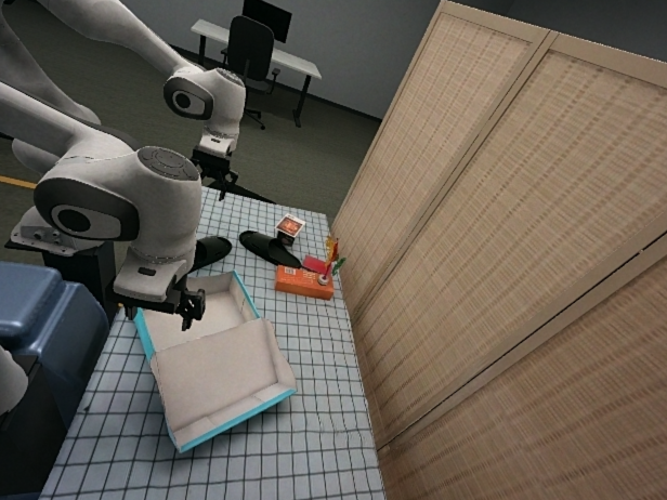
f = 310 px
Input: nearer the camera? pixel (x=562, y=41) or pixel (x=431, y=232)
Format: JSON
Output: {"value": "pixel (x=562, y=41)"}
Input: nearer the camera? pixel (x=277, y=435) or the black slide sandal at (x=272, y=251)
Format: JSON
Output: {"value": "pixel (x=277, y=435)"}
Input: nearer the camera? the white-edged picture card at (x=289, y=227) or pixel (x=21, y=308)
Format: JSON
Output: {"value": "pixel (x=21, y=308)"}
